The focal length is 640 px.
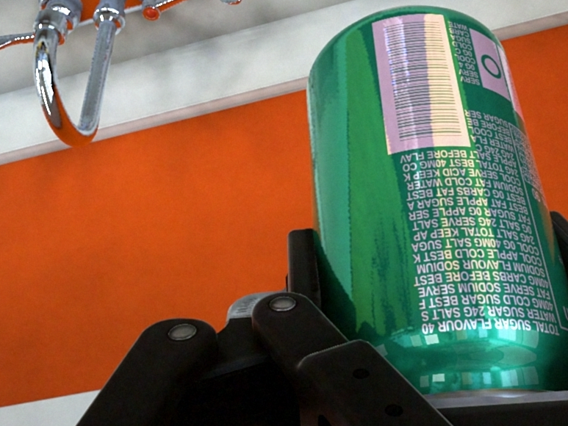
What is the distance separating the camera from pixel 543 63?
1.939 ft

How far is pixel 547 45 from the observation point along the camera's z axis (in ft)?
1.977

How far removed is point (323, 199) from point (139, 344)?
0.056m

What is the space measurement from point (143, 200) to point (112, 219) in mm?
36

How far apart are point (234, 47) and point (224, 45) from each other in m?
0.013

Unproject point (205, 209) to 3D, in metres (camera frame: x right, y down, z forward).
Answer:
(-0.074, -0.003, 0.610)

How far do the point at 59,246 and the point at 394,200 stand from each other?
1.841 feet

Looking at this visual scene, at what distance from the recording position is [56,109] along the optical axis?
19.20 inches

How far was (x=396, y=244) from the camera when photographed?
128 millimetres

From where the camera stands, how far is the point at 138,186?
654mm

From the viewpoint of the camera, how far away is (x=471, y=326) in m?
0.115

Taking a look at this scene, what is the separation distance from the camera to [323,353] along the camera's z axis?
99 millimetres

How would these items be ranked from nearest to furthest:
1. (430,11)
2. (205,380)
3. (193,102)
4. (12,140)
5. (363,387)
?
1. (363,387)
2. (205,380)
3. (430,11)
4. (193,102)
5. (12,140)

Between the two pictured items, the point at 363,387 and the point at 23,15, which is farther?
the point at 23,15

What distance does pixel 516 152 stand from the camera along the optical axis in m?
0.142

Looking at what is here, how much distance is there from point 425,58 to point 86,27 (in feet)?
2.109

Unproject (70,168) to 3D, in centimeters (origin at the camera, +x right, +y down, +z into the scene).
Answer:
(-22.9, -4.8, 70.0)

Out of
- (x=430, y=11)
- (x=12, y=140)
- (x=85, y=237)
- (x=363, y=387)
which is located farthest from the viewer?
(x=12, y=140)

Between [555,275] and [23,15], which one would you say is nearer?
[555,275]

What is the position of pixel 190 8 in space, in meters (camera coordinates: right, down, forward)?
(-0.102, -0.224, 0.700)

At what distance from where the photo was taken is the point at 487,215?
5.02 inches

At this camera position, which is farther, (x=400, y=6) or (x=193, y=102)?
(x=193, y=102)
